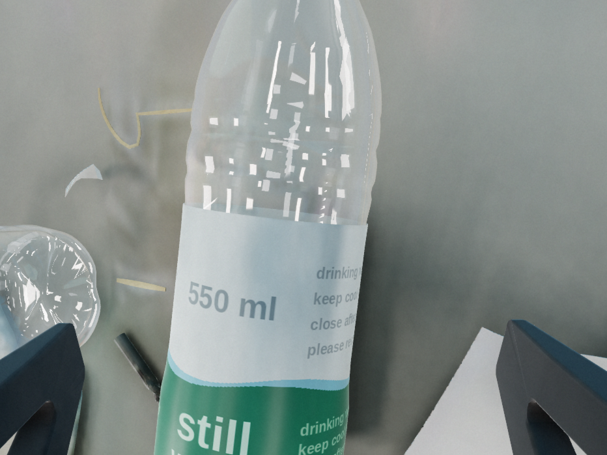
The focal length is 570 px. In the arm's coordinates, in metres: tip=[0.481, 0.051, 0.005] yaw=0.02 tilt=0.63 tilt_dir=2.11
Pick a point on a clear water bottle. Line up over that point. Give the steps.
Clear water bottle: pixel (260, 163)
Spot straight below the gripper: (385, 283)
Error right in the image ~ -0.023 m
Error up in the image ~ 0.039 m
Image right, in the arm's axes = (cos(yaw), sin(yaw)) = (cos(0.02), sin(0.02)) = (1.000, 0.020)
Image up, in the arm's axes = (-sin(yaw), cos(yaw)) = (-0.020, 1.000)
Move = error right * image right + error up * image up = -0.023 * (1.000, 0.020) + 0.039 * (-0.020, 1.000) = (-0.024, 0.039) m
Target = tip + move = (0.481, 0.051) + (-0.024, 0.039) = (0.457, 0.090) m
Distance to move = sqrt((-0.024)**2 + 0.039**2) = 0.046 m
Lined up before moving (within 0.02 m)? 0.046 >= 0.02, so no
